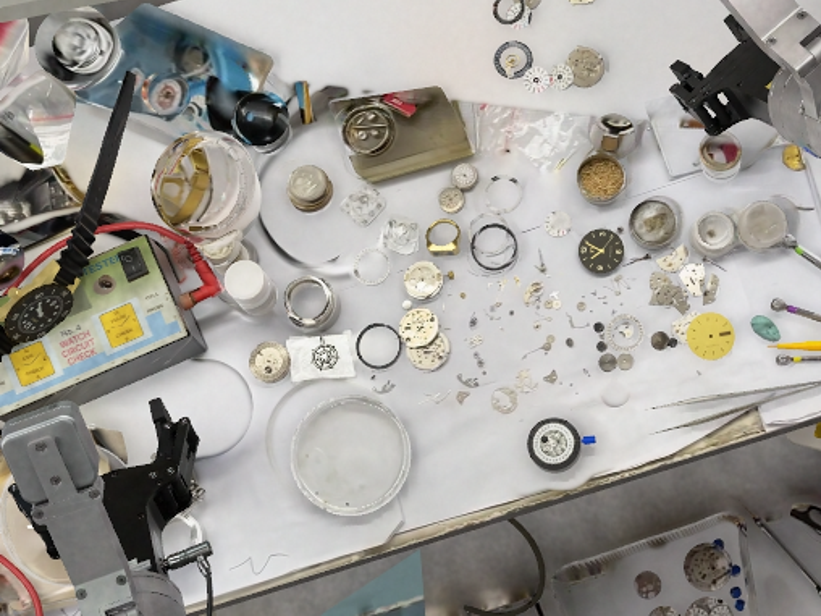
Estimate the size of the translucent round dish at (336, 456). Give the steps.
Physical size ≈ 7.6 cm
Opposite edges: (307, 497), (392, 412)
Size in pixels = √((392 − 307)² + (497 − 412)²) = 120 px
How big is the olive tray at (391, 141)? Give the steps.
Physical size ≈ 7.6 cm
Opposite edges: (344, 144), (457, 115)
Size in pixels = √((457 − 344)² + (144 − 115)²) = 117 px
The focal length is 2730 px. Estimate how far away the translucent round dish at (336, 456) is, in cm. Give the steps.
Depth = focal length × physical size / size in pixels = 2730 × 7.6 / 120 = 172.9 cm
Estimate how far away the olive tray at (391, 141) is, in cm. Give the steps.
Depth = focal length × physical size / size in pixels = 2730 × 7.6 / 117 = 177.3 cm
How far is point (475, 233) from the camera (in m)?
1.764
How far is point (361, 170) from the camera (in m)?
1.780
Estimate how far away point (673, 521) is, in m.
1.898
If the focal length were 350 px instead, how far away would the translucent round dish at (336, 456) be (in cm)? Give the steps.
Depth = focal length × physical size / size in pixels = 350 × 7.6 / 120 = 22.2 cm
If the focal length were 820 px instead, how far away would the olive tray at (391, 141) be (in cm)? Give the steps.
Depth = focal length × physical size / size in pixels = 820 × 7.6 / 117 = 53.3 cm
